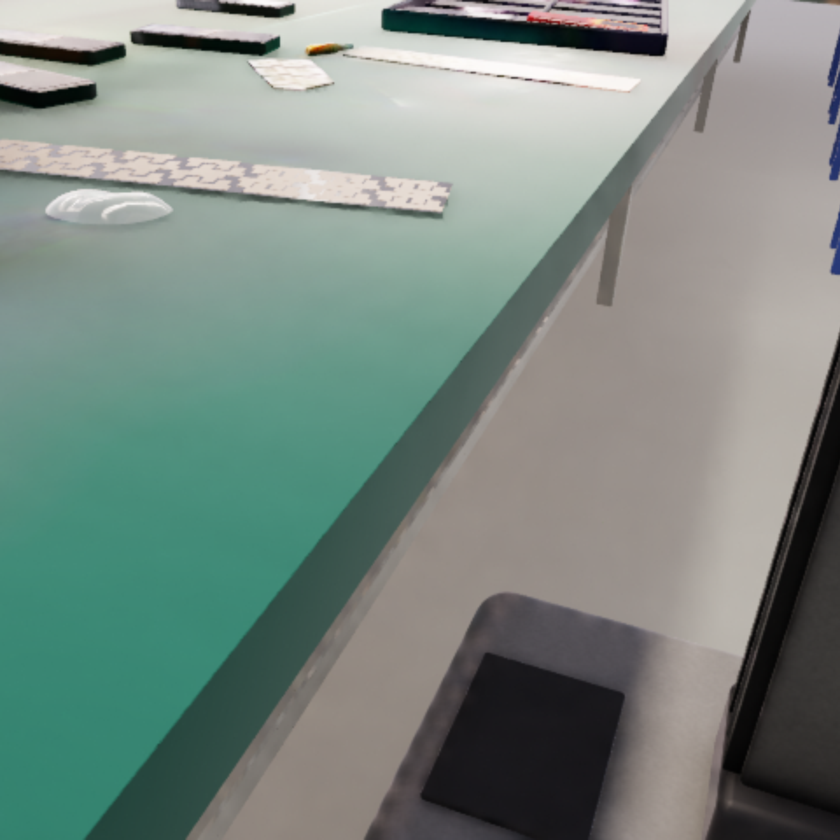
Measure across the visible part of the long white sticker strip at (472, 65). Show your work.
Physical size ≈ 26.2 cm
Edges: (350, 50), (634, 86)
Apparent size = √((634 - 350)² + (86 - 50)²) = 286 px
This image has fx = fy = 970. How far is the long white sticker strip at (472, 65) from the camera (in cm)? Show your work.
Depth = focal length · physical size / apparent size = 970 · 26.2 / 286 = 88.9 cm
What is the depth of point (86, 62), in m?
0.771
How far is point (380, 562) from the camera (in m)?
1.146
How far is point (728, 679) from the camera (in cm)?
101.7
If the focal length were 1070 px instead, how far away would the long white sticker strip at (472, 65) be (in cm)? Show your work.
Depth = focal length · physical size / apparent size = 1070 · 26.2 / 286 = 98.0 cm
